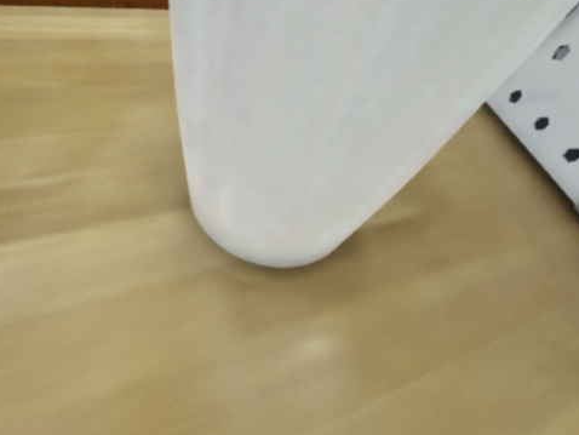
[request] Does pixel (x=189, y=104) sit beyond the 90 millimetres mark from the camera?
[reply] No
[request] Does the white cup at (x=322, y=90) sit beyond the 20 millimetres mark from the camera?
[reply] Yes
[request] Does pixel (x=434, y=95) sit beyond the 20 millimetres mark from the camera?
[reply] Yes
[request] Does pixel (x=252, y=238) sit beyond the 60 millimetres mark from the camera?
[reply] Yes
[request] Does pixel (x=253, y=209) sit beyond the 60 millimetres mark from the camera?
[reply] Yes
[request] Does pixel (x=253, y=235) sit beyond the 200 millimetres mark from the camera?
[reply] No
